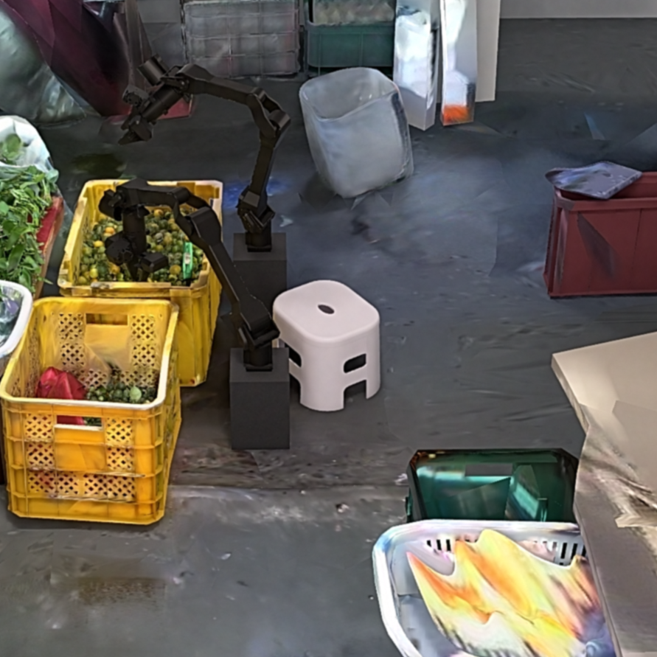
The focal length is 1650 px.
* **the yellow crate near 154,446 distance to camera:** 357 centimetres
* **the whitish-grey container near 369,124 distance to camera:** 479 centimetres
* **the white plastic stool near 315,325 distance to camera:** 404 centimetres
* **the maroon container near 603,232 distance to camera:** 437 centimetres
